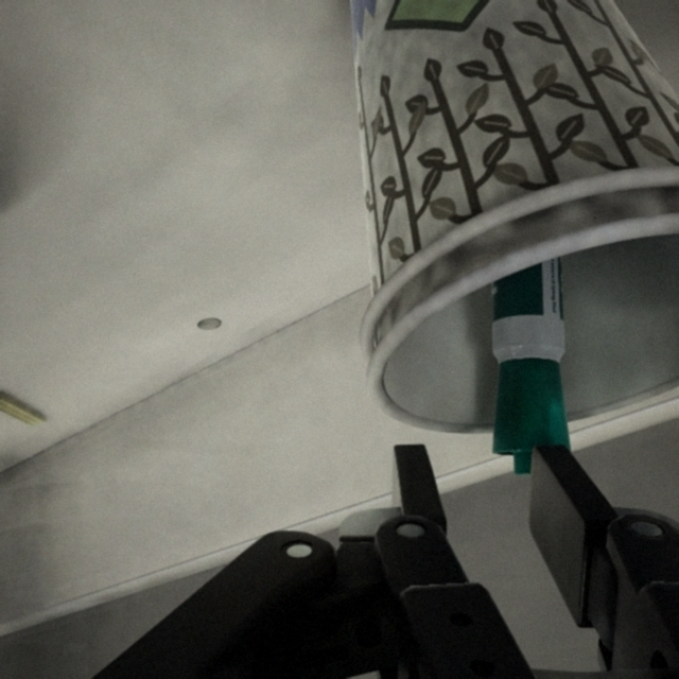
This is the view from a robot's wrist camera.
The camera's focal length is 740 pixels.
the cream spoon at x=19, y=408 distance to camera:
0.41 m
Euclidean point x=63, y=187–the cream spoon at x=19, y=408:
0.19 m
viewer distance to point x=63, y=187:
0.27 m
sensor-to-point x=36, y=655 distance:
0.45 m
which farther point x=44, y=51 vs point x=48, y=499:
point x=48, y=499
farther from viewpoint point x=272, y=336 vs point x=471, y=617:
point x=272, y=336
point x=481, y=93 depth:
0.14 m
